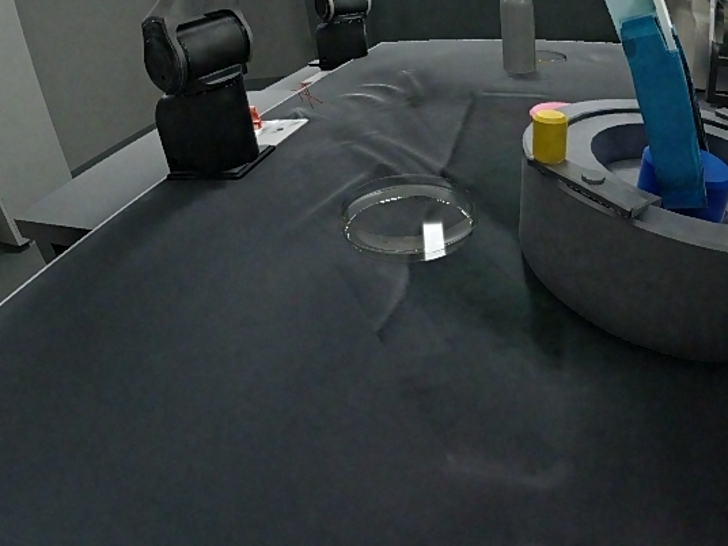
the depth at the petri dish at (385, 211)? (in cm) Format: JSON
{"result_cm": 35.6}
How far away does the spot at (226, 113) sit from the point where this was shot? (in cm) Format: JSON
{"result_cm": 42.5}
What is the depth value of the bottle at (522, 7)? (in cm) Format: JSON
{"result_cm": 59.8}
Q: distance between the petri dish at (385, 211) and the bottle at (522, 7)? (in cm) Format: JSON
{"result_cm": 45.9}
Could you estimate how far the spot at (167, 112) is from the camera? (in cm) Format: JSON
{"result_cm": 43.5}
